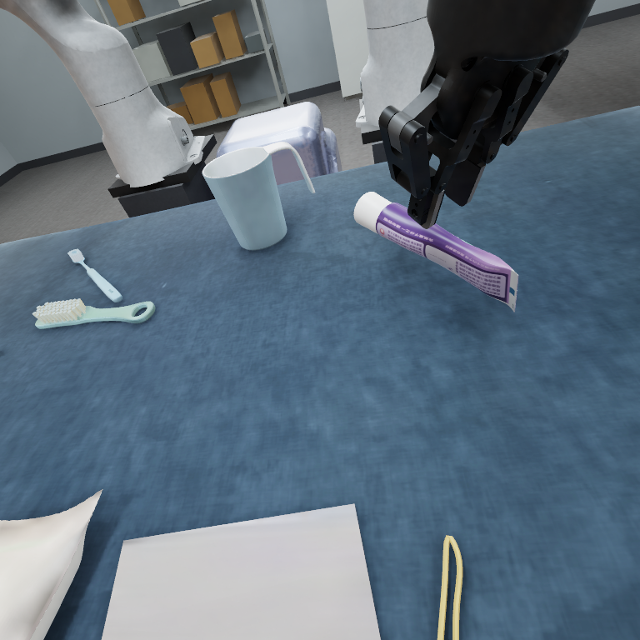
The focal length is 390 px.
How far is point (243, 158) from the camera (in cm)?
48.2
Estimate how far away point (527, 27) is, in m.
0.167
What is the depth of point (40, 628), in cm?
21.7
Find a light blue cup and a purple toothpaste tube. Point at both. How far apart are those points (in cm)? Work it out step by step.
Light blue cup: at (258, 199), depth ≈ 44.5 cm
Purple toothpaste tube: at (447, 252), depth ≈ 31.1 cm
Difference across the image ≈ 19.2 cm
Depth difference = 44.5 - 31.1 = 13.4 cm
Straight-line distance = √(difference across the image² + depth difference²) = √(19.2² + 13.4²) = 23.4 cm
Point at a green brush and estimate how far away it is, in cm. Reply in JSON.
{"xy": [57, 312], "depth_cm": 45.7}
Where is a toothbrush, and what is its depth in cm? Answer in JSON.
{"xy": [97, 277], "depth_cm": 52.2}
